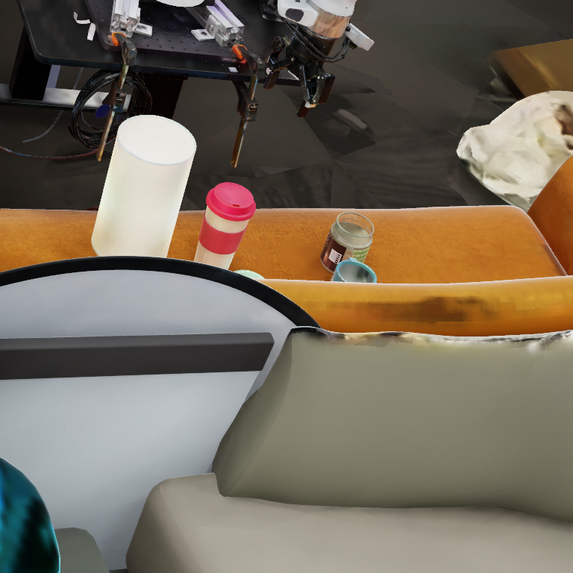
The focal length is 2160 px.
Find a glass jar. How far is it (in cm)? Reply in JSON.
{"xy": [356, 228], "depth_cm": 432.3}
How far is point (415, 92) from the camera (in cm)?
589.6
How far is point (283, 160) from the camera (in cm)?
543.3
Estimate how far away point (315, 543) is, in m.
3.427
